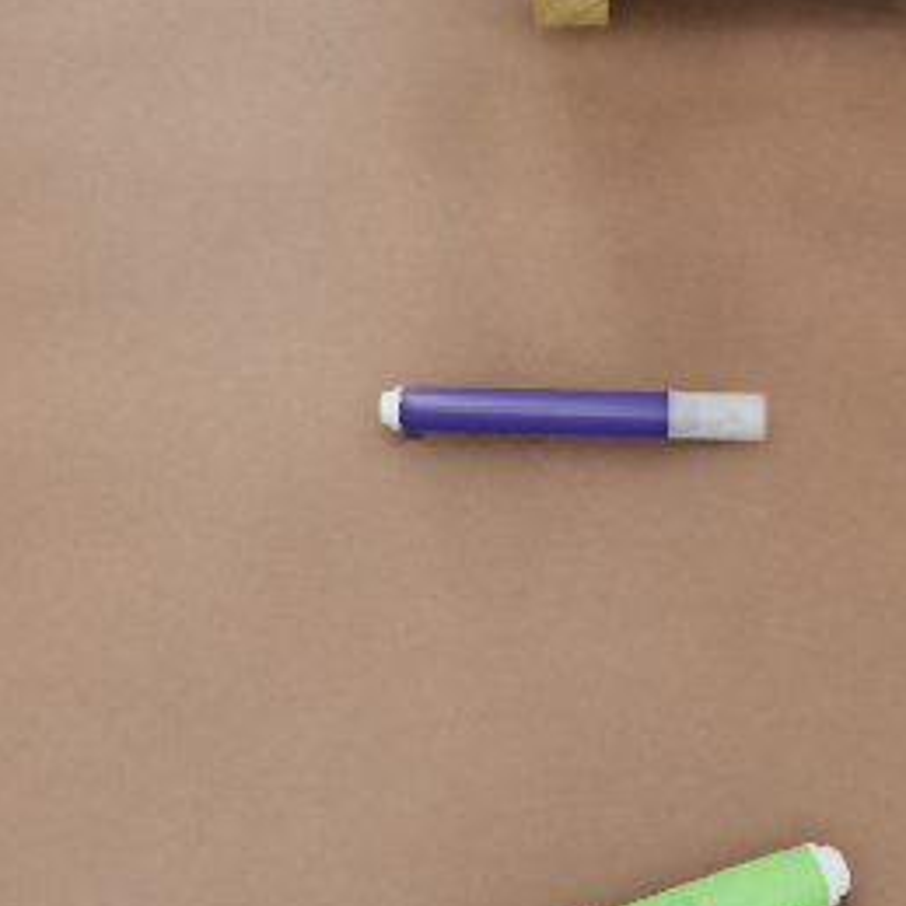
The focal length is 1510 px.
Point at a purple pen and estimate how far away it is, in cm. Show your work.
Location: (453, 400)
Endpoints: (381, 408), (667, 414)
Apparent size = √((667 − 381)² + (414 − 408)²) = 286 px
Physical size ≈ 10.0 cm
Depth = focal length × physical size / apparent size = 1510 × 10.0 / 286 = 52.8 cm
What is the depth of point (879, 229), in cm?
63.6
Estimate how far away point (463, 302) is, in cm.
60.6
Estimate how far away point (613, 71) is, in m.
0.773
